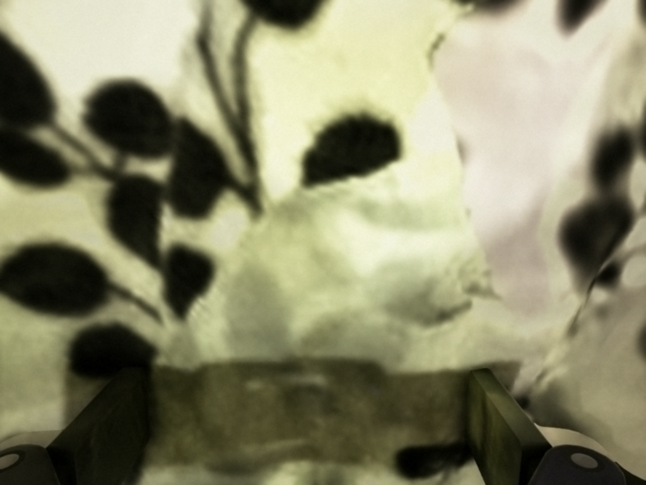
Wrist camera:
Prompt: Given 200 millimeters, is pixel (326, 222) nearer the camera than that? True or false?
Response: True.

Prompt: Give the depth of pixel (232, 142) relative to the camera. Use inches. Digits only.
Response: 4.3

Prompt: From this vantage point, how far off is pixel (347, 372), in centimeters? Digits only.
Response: 11.2

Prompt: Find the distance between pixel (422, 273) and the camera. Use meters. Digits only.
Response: 0.110

